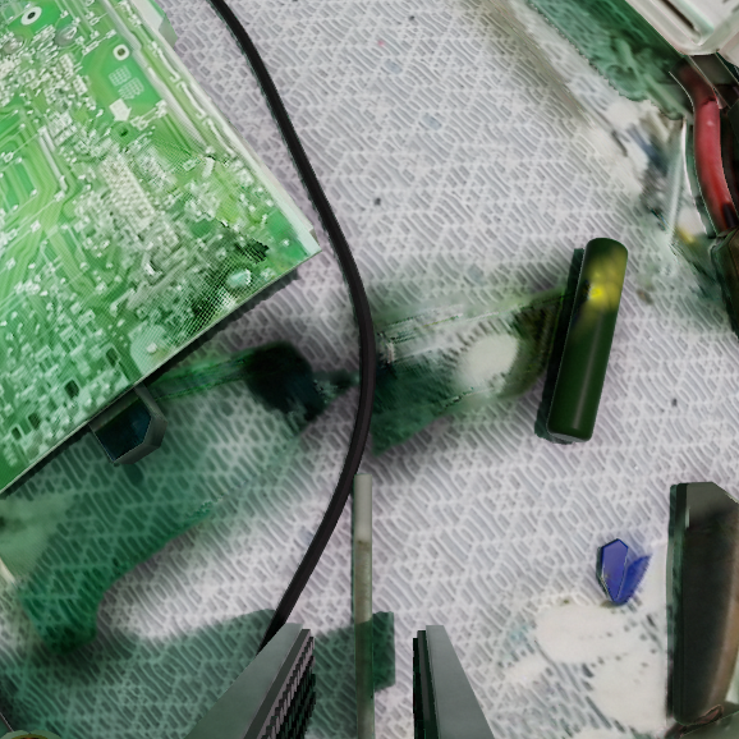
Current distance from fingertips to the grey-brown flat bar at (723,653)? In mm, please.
That's about 115 mm.
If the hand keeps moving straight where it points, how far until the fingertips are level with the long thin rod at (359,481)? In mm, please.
About 32 mm.
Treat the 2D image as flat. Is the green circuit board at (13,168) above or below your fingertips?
In the 2D image, the green circuit board at (13,168) is above the fingertips.
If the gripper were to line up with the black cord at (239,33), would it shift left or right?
Going by the photo, left.
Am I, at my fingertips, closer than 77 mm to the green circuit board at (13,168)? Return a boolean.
False
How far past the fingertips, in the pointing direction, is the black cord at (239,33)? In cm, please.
4 cm along the approach axis.
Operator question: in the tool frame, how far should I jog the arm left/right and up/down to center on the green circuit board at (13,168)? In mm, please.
The alignment correction needed for the green circuit board at (13,168) in the end effector's frame is 115 mm to the left and 141 mm up.
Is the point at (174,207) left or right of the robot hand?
Pretty sure it's left.
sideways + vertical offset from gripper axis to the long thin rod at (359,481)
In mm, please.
Move the gripper 3 mm to the left and 44 mm up.
